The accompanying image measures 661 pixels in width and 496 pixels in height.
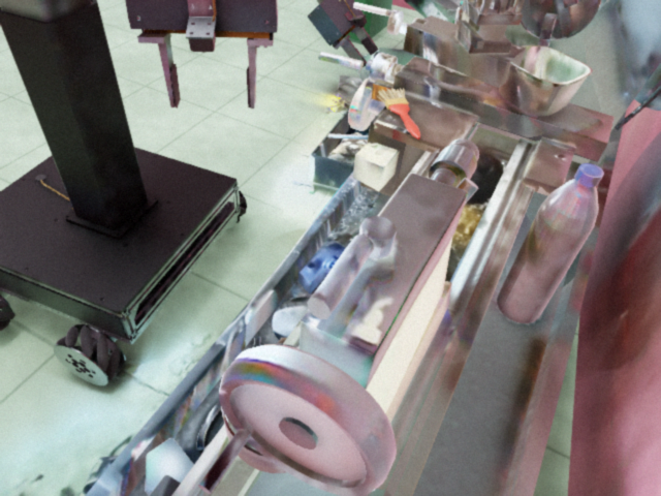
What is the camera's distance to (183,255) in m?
1.442

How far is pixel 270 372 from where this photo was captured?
291 millimetres

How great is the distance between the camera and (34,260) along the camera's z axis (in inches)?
48.57

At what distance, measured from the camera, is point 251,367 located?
0.983ft

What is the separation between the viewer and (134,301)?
1188mm

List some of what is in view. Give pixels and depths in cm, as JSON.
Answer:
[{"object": "blue capped plastic bottle", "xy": [552, 254], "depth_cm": 72.9}, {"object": "tailstock handwheel", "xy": [264, 401], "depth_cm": 32.0}, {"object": "red handled paint brush", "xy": [398, 101], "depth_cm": 85.6}, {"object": "open metal container", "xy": [542, 95], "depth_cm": 78.0}]

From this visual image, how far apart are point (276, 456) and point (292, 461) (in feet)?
0.040

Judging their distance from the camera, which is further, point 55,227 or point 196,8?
point 55,227

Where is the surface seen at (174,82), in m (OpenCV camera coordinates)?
(-0.174, -0.185, 0.561)

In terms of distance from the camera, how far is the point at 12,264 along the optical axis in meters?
1.222

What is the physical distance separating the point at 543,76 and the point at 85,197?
106.9 cm

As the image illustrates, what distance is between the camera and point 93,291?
1179mm

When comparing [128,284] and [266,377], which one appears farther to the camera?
[128,284]

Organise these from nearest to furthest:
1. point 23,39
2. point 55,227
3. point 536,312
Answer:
point 536,312
point 23,39
point 55,227

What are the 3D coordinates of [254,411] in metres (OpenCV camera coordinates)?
(-0.051, 0.110, 0.337)

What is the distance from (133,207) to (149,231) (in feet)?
0.264

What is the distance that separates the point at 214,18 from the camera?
0.510 metres

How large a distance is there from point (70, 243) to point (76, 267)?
3.54 inches
